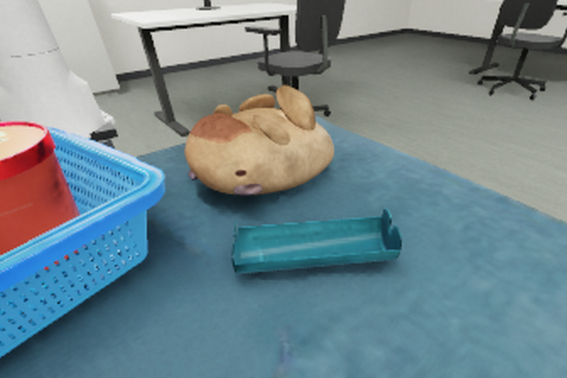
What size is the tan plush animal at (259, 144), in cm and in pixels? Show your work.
Physical size ≈ 19.7 cm
Opposite edges: (189, 166), (321, 126)
Size in the image = √((321 - 189)² + (166 - 126)²) = 138 px
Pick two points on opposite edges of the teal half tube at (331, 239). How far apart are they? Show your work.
Physical size ≈ 18.0 cm
Opposite edges: (233, 249), (401, 233)
Size in the image = √((401 - 233)² + (249 - 233)²) = 169 px
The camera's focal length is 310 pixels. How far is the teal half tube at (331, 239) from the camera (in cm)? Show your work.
Distance = focal length × physical size / size in the image = 310 × 18.0 / 169 = 33.0 cm
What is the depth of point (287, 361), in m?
0.258
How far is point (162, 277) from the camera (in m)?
0.330
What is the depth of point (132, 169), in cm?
30.6
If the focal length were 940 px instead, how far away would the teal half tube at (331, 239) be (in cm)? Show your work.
Distance = focal length × physical size / size in the image = 940 × 18.0 / 169 = 100.1 cm
